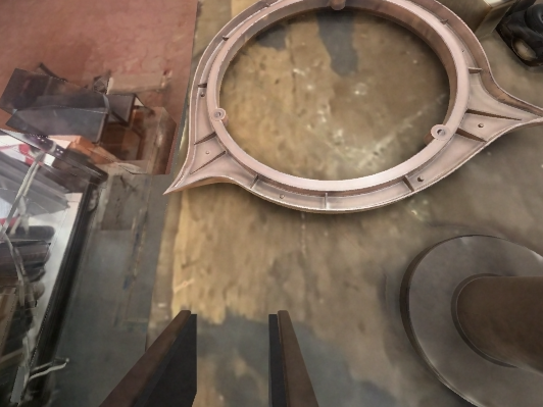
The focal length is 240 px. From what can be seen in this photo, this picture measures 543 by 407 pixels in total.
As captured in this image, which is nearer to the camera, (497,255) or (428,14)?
(497,255)

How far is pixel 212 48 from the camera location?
9.21 inches

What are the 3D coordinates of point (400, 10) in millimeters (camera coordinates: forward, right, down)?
(219, 115, -174)

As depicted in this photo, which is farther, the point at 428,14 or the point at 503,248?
the point at 428,14

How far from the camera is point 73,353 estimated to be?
1005mm

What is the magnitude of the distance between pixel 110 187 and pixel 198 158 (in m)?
1.289

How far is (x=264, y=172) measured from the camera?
18.1cm

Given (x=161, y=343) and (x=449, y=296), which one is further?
(x=449, y=296)

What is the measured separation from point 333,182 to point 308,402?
139 millimetres

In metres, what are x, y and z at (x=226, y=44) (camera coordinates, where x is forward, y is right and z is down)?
(0.227, -0.044, -0.152)

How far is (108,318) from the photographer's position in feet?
3.384

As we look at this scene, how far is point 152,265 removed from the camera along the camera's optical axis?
3.544ft

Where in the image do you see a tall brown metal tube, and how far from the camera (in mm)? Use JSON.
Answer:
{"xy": [452, 294], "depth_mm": 151}

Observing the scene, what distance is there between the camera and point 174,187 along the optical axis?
18.5 centimetres

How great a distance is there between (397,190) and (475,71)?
119 mm

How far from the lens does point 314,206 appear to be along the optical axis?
0.582 ft

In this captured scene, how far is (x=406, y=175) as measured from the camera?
0.171 m

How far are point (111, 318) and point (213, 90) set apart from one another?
1.186 meters
